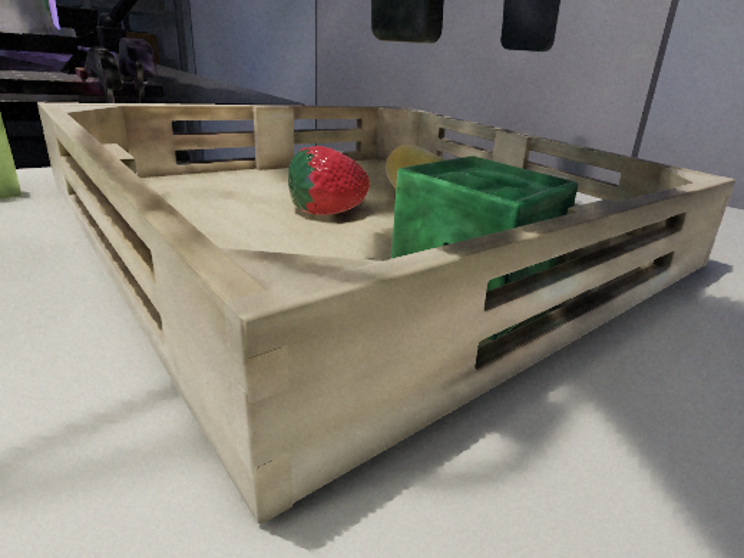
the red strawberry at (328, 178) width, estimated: 48 mm
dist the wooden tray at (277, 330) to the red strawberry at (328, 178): 190 mm
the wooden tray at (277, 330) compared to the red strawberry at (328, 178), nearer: the wooden tray
